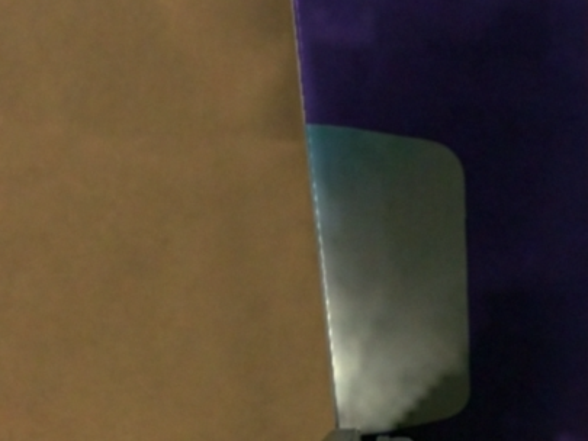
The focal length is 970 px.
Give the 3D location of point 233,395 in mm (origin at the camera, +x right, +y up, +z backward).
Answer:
(-12, -36, -199)

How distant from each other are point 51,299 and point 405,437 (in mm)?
84

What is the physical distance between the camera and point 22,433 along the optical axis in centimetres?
20.4

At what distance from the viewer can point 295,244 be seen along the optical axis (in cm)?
18.9

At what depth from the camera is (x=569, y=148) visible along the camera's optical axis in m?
0.128

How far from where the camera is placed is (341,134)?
0.132 metres

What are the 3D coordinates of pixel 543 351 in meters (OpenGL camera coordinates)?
(0.036, -0.019, -0.137)

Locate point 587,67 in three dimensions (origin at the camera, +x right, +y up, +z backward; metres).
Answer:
(0.039, 0.020, -0.125)

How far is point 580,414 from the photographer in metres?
0.139

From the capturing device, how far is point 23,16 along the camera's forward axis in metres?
0.181

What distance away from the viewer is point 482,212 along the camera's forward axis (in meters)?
0.132

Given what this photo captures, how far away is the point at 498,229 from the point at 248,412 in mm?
86

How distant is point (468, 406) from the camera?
0.141 m

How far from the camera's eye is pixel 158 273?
192mm
